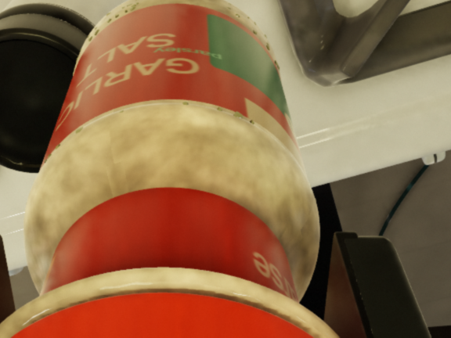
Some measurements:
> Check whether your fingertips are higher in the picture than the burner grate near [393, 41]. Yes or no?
No.
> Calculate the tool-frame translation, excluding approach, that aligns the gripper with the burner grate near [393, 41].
Move 83 millimeters to the right and 39 millimeters down.
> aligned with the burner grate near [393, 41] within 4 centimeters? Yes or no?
No.
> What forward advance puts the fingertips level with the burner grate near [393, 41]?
198 millimeters from the fingertips.
